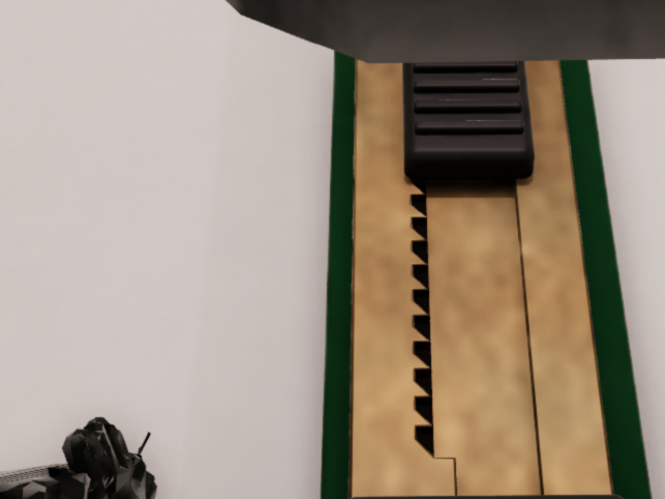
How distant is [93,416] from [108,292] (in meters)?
0.015

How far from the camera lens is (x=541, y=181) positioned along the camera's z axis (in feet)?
0.449

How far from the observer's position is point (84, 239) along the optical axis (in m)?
0.150

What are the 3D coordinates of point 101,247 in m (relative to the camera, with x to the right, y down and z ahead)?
(-0.025, 0.000, 0.149)

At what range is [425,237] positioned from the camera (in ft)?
0.440

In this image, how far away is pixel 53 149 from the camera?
0.159 m

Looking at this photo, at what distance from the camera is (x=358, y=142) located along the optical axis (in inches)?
5.57

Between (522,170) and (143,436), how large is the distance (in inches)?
1.78

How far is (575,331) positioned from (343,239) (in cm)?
2.5

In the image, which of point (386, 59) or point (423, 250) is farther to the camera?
point (423, 250)

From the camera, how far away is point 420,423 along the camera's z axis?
0.391ft

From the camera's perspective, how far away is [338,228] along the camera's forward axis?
136mm

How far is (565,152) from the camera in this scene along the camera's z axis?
0.139m

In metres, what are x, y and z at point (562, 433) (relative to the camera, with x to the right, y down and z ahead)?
(0.020, 0.016, 0.118)

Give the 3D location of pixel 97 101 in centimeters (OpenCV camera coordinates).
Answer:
(-2.8, -1.7, 16.4)

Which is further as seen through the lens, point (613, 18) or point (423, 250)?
point (423, 250)

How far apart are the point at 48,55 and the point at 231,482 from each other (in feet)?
0.214

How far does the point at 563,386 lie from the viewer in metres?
0.121

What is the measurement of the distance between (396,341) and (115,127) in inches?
2.06
